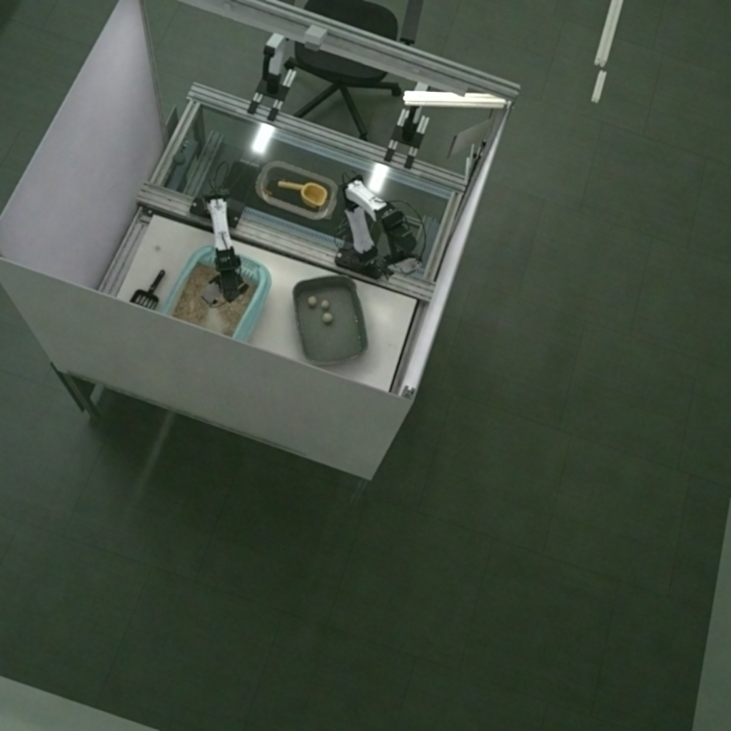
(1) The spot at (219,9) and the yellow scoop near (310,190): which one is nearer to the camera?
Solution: spot at (219,9)
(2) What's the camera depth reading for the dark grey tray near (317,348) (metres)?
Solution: 3.39
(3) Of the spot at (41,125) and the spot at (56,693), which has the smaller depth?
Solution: spot at (56,693)
